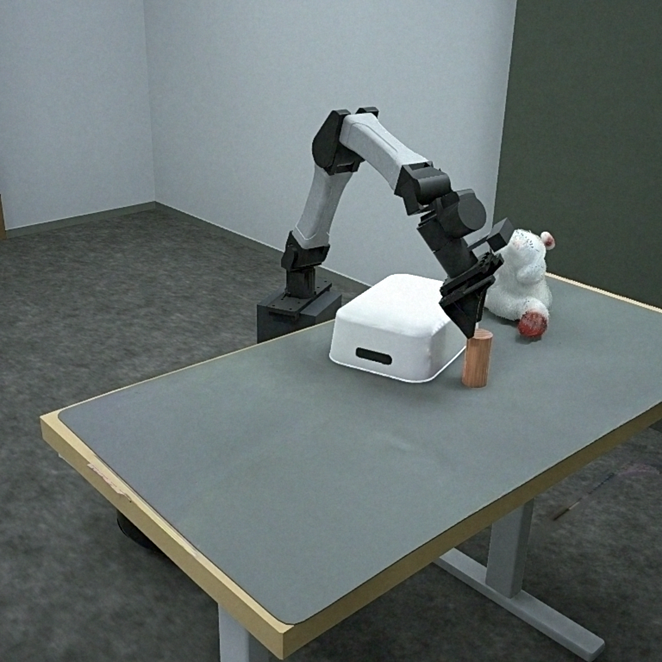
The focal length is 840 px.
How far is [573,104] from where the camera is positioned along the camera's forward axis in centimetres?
276.4

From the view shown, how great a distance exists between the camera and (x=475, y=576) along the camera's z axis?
2.128 meters

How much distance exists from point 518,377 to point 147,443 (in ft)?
2.194

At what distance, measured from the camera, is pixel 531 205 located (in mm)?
2988

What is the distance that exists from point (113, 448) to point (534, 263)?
91.3cm

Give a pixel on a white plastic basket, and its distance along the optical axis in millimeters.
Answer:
(419, 340), 1471 millimeters

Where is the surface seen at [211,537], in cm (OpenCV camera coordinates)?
(-15.5, 26.8, 109.0)

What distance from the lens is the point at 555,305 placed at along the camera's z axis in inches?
72.49

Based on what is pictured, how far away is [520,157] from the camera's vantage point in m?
2.968

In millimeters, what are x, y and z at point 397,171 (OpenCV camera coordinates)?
(112, -268, 1414)

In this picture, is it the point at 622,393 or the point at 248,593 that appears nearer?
the point at 248,593

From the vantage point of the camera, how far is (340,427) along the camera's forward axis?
134.8cm

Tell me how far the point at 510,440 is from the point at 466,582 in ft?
3.081

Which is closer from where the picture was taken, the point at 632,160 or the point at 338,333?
the point at 338,333

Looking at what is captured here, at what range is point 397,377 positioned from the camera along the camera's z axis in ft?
4.927

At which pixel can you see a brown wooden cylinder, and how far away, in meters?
(475, 353), 1.457 meters

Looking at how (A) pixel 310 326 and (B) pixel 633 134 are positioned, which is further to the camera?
(B) pixel 633 134

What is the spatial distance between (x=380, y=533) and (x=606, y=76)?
2049 millimetres

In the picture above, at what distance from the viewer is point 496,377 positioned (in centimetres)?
152.0
